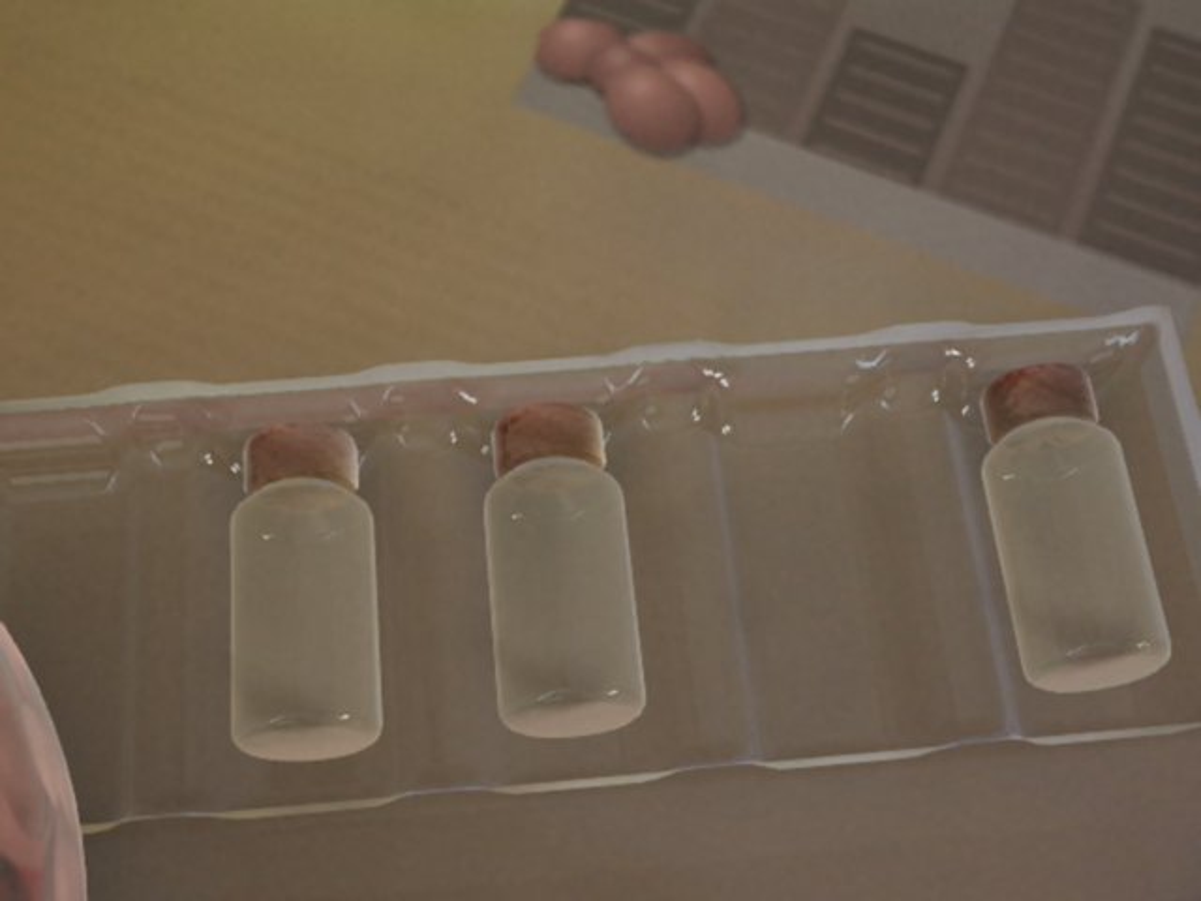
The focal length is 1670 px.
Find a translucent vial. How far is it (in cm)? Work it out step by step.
Pixel: (571, 564)
Opposite edges: (539, 403), (575, 735)
Size in the image = √((575 − 539)² + (735 − 403)²) = 334 px
Physical size ≈ 4.3 cm
Depth = focal length × physical size ÷ size in the image = 1670 × 4.3 ÷ 334 = 21.5 cm
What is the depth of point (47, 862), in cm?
16.2
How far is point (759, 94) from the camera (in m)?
0.271
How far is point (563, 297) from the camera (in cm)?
25.5
